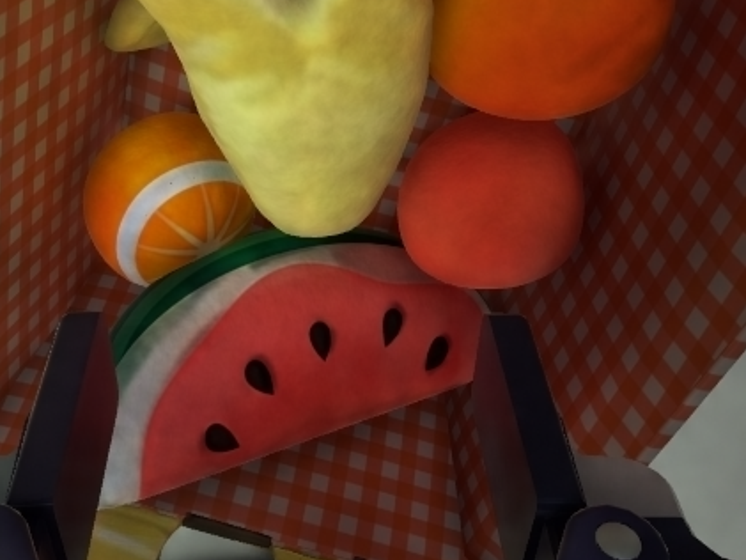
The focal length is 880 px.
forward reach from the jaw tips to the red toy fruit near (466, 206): 7.9 cm
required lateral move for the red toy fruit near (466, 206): right
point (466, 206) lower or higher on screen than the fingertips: higher
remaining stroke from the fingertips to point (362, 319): 7.9 cm
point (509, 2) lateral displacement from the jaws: right 4.8 cm
